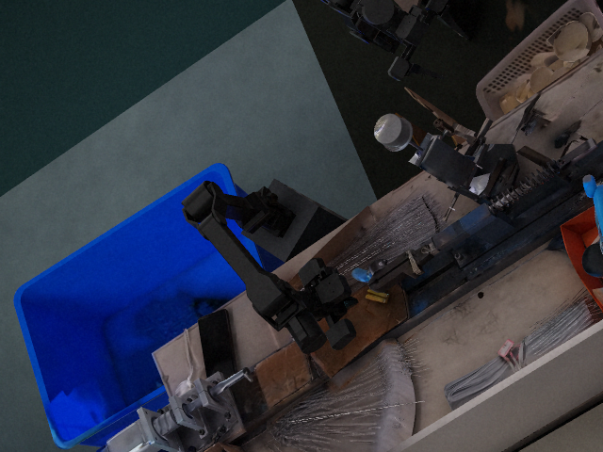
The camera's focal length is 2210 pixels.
Query: Point (x=214, y=43) and the dark blue machine at pixel (x=458, y=275): distance? Roughly is fine. Don't use digits.
Result: five feet
Query: Next: point (x=186, y=9) or point (x=594, y=420), which is closer to the camera?
Result: point (x=594, y=420)
Query: Can you tell how far the dark blue machine at pixel (x=458, y=275) is from the camera? Roughly is fine. Don't use digits.
Result: fifteen feet
